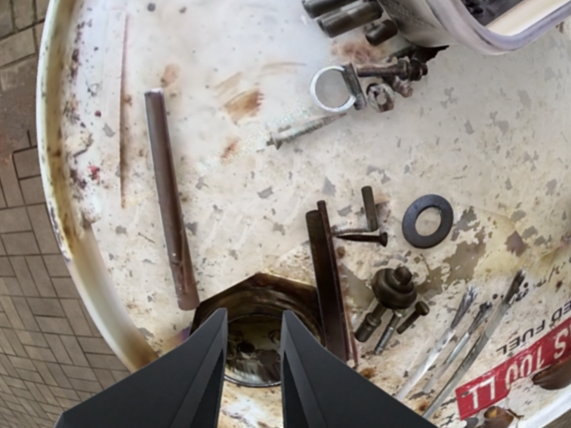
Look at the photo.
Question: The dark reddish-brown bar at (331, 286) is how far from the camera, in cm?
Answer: 16 cm or so.

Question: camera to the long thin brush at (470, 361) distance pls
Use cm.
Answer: I'd say 19 cm.

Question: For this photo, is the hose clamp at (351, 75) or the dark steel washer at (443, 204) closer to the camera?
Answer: The hose clamp is nearer.

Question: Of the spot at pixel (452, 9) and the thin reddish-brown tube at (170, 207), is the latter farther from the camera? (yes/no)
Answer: yes

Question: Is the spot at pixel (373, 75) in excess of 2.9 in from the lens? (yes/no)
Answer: yes

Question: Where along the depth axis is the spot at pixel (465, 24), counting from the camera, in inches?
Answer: It's 3 in away.

